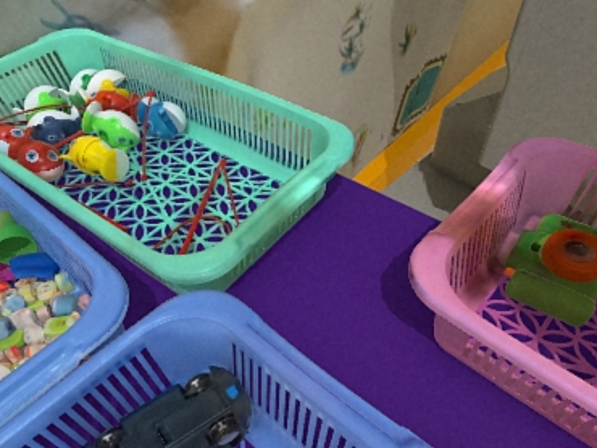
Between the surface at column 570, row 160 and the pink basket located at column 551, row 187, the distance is 1.7 centimetres.
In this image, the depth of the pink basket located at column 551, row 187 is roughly 22.8 centimetres.
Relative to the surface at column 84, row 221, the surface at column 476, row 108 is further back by 50.9 centimetres.
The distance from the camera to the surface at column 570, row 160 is 21.7 centimetres.
